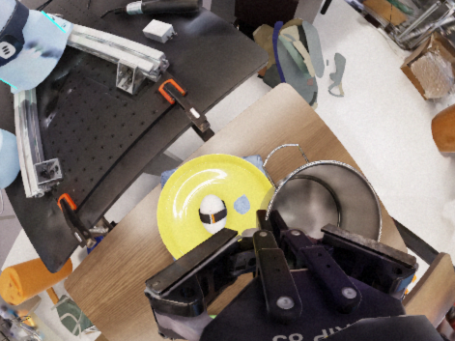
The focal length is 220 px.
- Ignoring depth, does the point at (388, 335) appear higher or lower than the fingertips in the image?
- The point at (388, 335) is lower in the image.
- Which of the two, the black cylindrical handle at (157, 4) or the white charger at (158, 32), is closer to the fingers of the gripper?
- The white charger is the closer one.
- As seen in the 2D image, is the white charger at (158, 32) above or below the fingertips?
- The white charger at (158, 32) appears above the fingertips in the 2D image.
